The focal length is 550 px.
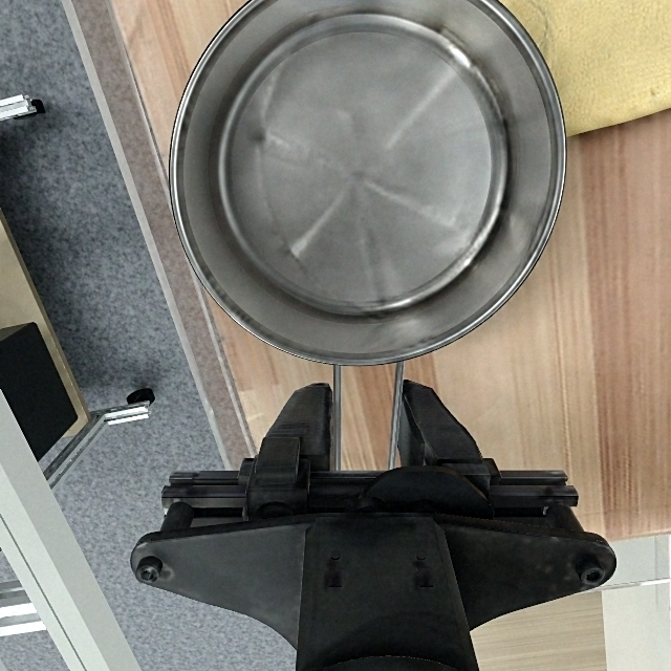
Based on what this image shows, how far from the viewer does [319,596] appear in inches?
3.68

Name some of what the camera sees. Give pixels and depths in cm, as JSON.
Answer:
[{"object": "silver metal pan", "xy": [305, 152], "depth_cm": 16.1}]

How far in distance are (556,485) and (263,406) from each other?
12.3 centimetres

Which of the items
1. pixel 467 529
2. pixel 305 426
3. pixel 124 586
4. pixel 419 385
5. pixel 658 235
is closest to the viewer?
pixel 467 529

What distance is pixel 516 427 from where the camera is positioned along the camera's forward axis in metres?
0.224

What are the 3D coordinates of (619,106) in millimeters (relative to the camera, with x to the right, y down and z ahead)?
(88, -71, 170)

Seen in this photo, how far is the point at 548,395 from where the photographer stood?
218 mm

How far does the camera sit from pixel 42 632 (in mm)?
1107

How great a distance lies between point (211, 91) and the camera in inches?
5.51

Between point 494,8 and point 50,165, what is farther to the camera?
point 50,165

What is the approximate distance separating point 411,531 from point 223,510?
5.0cm

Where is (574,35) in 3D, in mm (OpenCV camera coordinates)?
(71, -90, 164)

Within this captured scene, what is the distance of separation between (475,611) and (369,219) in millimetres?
109

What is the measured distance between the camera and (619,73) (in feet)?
0.549

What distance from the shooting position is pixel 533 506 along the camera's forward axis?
0.444ft

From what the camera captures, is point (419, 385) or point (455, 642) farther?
point (419, 385)

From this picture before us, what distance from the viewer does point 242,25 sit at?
127mm

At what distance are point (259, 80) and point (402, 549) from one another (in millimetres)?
128
